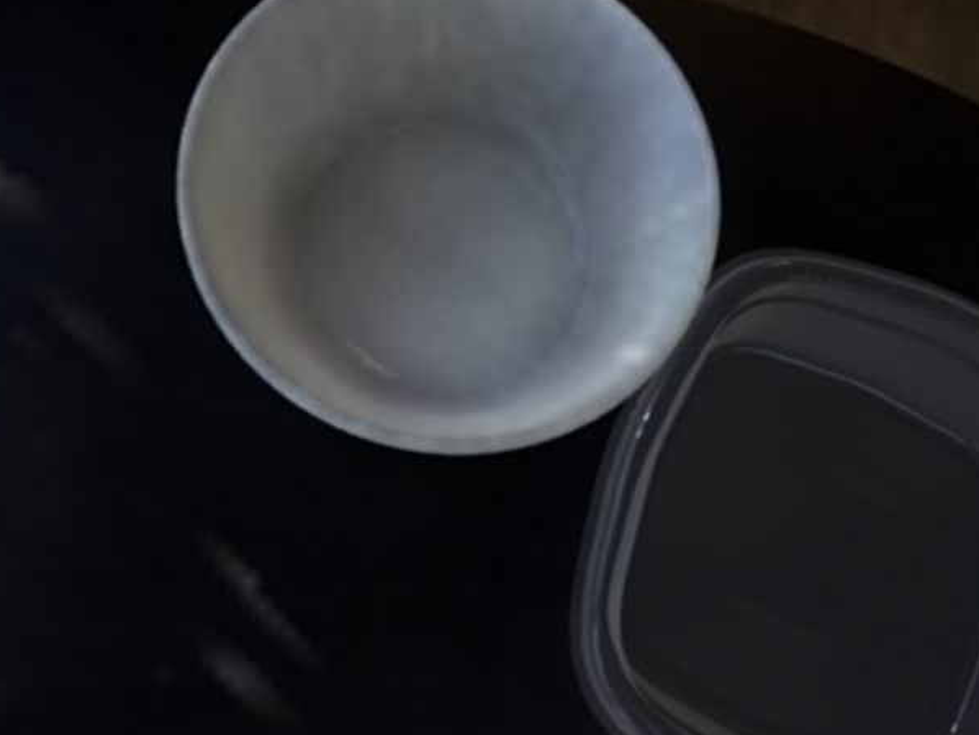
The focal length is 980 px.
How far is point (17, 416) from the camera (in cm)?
33.0
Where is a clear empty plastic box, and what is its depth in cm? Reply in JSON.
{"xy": [852, 493], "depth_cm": 35.7}
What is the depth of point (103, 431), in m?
0.332
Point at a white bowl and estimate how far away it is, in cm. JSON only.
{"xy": [506, 187], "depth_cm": 36.4}
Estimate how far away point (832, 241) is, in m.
0.384
